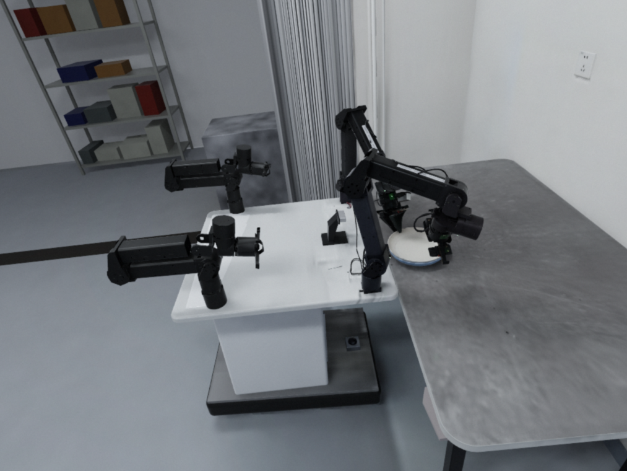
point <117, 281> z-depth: 111.1 centimeters
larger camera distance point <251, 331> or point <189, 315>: point <251, 331>
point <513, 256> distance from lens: 128.3 centimeters
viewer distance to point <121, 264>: 108.2 centimeters
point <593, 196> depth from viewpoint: 138.5 centimeters
